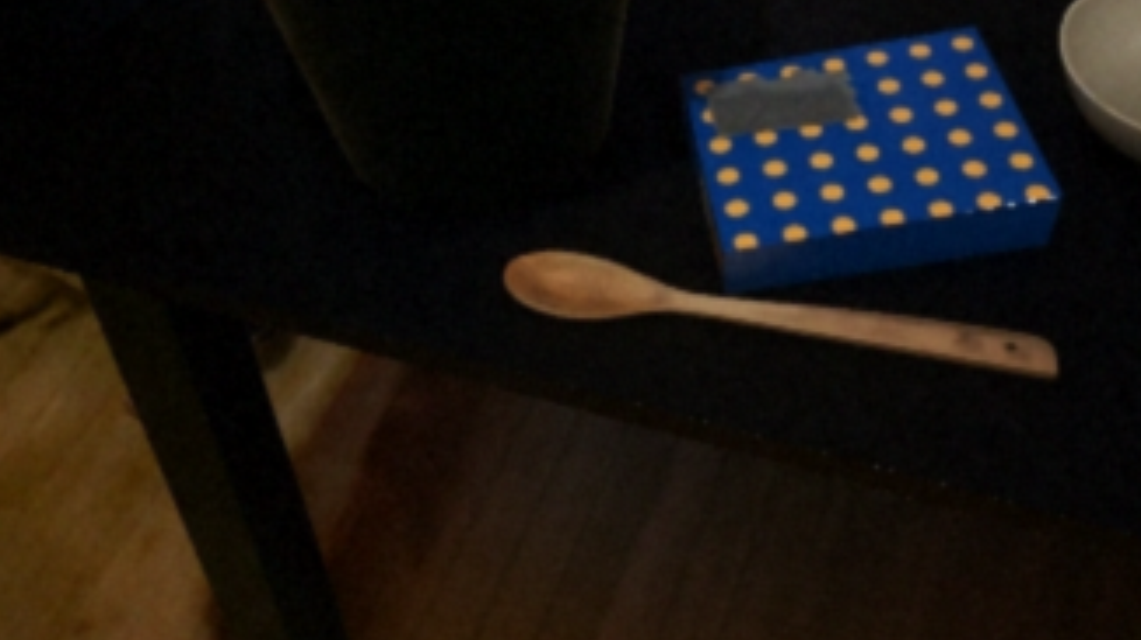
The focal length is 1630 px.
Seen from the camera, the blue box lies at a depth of 916 millimetres.
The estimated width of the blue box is 194 millimetres.
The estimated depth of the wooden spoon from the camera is 923 millimetres.
